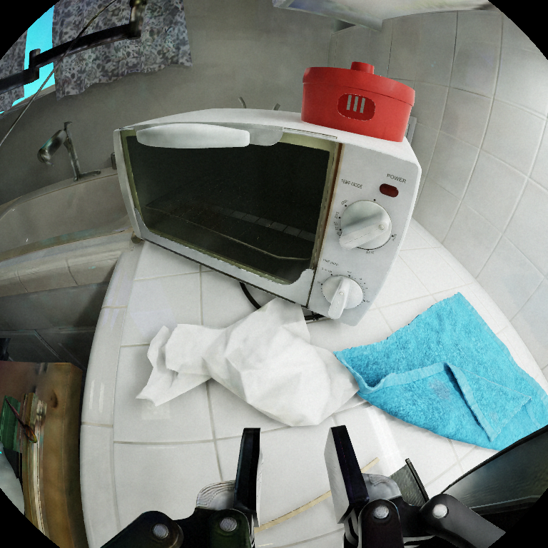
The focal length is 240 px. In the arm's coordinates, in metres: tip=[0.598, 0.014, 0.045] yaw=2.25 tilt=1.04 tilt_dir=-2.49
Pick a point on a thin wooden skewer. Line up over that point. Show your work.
Thin wooden skewer: at (290, 515)
Going straight down, the gripper lands at: (276, 457)
Error right in the image ≈ 0.010 m
Error up in the image ≈ -0.054 m
Image right, in the arm's axes = (cos(yaw), sin(yaw)) = (cos(2.25), sin(2.25)) = (-0.628, 0.778)
Image up, in the arm's axes = (-sin(yaw), cos(yaw)) = (-0.778, -0.628)
Move = error right × image right + error up × image up = 0.010 × (-0.628, 0.778) + (-0.054) × (-0.778, -0.628) = (0.036, 0.042) m
Goal = tip + move = (0.598, 0.014) + (0.036, 0.042) = (0.634, 0.056) m
Distance to move = √(0.036² + 0.042²) = 0.055 m
Lined up already (within 0.02 m)? 0.055 ≥ 0.02, so no
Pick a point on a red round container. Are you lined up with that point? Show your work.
Red round container: at (330, 101)
Going straight down, the gripper lands at: (276, 457)
Error right in the image ≈ 0.035 m
Error up in the image ≈ 0.221 m
Image right, in the arm's axes = (cos(yaw), sin(yaw)) = (cos(2.25), sin(2.25)) = (-0.628, 0.778)
Image up, in the arm's axes = (-sin(yaw), cos(yaw)) = (-0.778, -0.628)
Move = error right × image right + error up × image up = 0.035 × (-0.628, 0.778) + 0.221 × (-0.778, -0.628) = (-0.194, -0.112) m
Goal = tip + move = (0.598, 0.014) + (-0.194, -0.112) = (0.404, -0.098) m
Distance to move = √((-0.194)² + (-0.112)²) = 0.224 m
Lined up (within 0.02 m)? 0.224 ≥ 0.02, so no
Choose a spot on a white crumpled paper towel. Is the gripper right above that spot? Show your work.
White crumpled paper towel: at (290, 374)
Going straight down, the gripper lands at: (276, 457)
Error right in the image ≈ 0.010 m
Error up in the image ≈ 0.071 m
Image right, in the arm's axes = (cos(yaw), sin(yaw)) = (cos(2.25), sin(2.25)) = (-0.628, 0.778)
Image up, in the arm's axes = (-sin(yaw), cos(yaw)) = (-0.778, -0.628)
Move = error right × image right + error up × image up = 0.010 × (-0.628, 0.778) + 0.071 × (-0.778, -0.628) = (-0.062, -0.037) m
Goal = tip + move = (0.598, 0.014) + (-0.062, -0.037) = (0.536, -0.023) m
Distance to move = √((-0.062)² + (-0.037)²) = 0.072 m
Lined up (within 0.02 m)? 0.072 ≥ 0.02, so no
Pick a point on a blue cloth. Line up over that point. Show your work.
Blue cloth: at (494, 404)
Going straight down, the gripper lands at: (276, 457)
Error right in the image ≈ 0.256 m
Error up in the image ≈ 0.004 m
Image right, in the arm's axes = (cos(yaw), sin(yaw)) = (cos(2.25), sin(2.25)) = (-0.628, 0.778)
Image up, in the arm's axes = (-sin(yaw), cos(yaw)) = (-0.778, -0.628)
Move = error right × image right + error up × image up = 0.256 × (-0.628, 0.778) + 0.004 × (-0.778, -0.628) = (-0.164, 0.197) m
Goal = tip + move = (0.598, 0.014) + (-0.164, 0.197) = (0.434, 0.211) m
Distance to move = √((-0.164)² + 0.197²) = 0.256 m
Lined up already (within 0.02 m)? 0.256 ≥ 0.02, so no
